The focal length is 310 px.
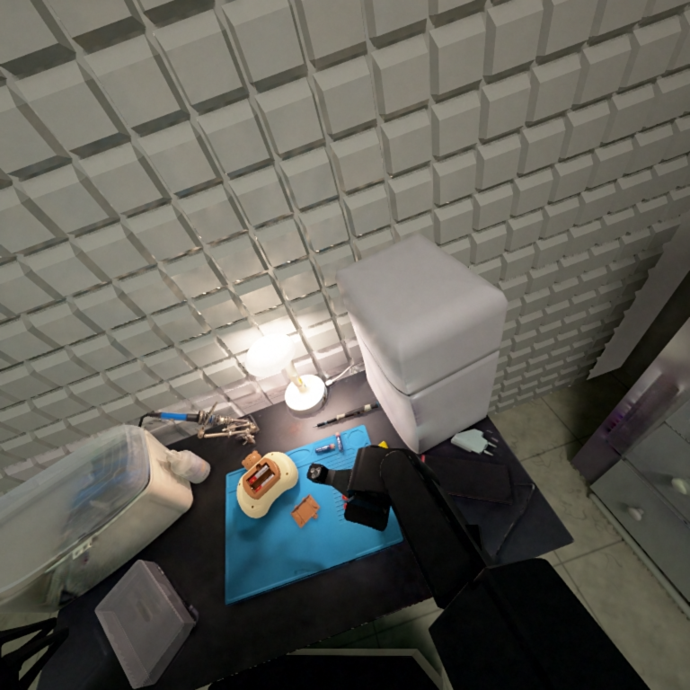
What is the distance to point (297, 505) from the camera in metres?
0.602

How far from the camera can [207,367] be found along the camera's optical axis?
0.705 meters

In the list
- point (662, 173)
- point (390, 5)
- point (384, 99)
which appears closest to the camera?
point (390, 5)

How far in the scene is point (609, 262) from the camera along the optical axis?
80.3cm

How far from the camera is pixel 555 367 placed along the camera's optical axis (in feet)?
3.729

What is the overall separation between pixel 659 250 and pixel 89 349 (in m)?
1.378

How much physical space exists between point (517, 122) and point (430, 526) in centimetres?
60.6

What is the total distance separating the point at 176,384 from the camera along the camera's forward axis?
70.5 cm

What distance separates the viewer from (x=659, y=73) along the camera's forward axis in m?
0.505

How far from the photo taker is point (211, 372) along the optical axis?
27.79 inches

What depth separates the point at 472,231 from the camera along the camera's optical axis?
0.643 metres

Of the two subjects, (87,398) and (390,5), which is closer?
(390,5)

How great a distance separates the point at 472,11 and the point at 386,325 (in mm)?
428

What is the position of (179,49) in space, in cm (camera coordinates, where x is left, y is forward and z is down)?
(18.8, 34.9, -33.4)

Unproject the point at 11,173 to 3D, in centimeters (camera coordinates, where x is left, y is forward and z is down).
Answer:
(41.8, 38.6, -21.4)

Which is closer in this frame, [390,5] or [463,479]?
[390,5]

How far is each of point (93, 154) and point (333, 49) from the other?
33.7 cm
